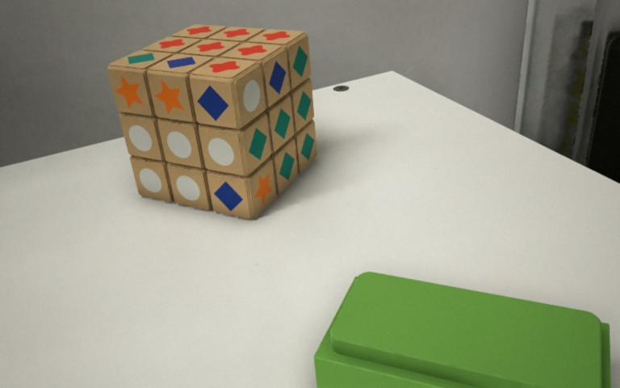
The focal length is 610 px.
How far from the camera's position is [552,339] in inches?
5.26

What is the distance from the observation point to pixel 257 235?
0.221 meters

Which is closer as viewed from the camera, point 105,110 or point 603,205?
point 603,205

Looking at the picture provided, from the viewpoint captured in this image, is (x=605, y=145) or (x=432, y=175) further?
(x=605, y=145)

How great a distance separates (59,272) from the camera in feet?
0.689

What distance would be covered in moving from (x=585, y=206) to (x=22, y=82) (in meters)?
0.534

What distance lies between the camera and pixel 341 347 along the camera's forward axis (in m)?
0.139

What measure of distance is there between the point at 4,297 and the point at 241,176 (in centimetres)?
8.9

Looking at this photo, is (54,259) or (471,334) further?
(54,259)

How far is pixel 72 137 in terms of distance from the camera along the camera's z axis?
627mm

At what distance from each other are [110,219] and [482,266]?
0.141 meters

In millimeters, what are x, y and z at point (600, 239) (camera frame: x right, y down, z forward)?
(97, 15, 203)

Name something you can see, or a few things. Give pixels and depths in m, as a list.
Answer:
- puzzle cube [190, 86]: 0.209 m

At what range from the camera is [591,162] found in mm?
1084

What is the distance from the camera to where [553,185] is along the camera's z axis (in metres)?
0.235

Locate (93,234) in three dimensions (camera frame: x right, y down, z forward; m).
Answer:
(-0.082, 0.015, 0.229)

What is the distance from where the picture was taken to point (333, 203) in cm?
23.6

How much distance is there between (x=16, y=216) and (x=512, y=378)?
203mm
